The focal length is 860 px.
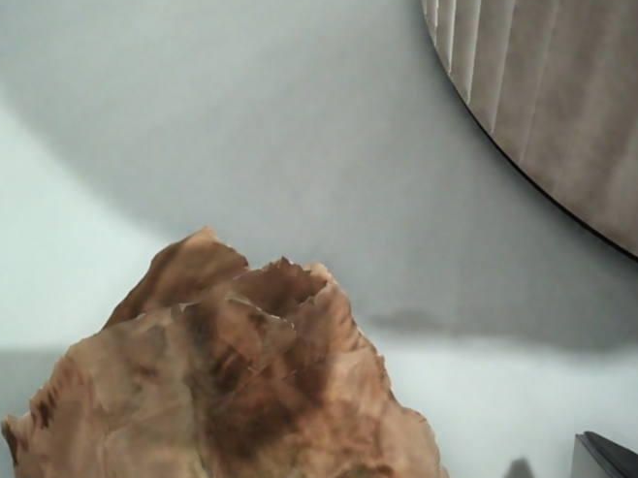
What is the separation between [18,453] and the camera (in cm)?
12.1

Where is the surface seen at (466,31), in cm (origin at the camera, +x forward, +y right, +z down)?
(16.6, 2.9, -4.0)

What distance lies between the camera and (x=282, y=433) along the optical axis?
11.1 cm

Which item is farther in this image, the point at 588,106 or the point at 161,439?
the point at 588,106

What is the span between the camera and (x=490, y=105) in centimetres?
16.8

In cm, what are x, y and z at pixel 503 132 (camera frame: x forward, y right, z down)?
(16.8, 3.6, -2.1)

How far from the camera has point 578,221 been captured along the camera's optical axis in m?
0.164

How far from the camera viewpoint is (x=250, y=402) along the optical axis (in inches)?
4.21

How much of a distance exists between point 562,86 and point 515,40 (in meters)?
0.012

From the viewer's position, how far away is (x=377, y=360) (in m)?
0.110

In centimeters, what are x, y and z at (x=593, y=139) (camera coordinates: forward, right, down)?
(14.5, 4.6, -1.7)

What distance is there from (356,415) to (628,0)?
0.068 metres

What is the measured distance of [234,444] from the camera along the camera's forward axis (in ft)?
0.344

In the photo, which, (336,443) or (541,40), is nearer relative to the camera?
(336,443)

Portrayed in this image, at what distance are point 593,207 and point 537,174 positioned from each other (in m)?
0.014

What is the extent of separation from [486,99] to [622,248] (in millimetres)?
39

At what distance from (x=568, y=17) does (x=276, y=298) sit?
6.5cm

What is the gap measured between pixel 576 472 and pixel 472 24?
0.084 m

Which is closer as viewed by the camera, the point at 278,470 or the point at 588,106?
the point at 278,470

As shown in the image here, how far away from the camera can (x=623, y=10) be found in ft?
0.398

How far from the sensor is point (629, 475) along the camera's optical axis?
0.104 metres
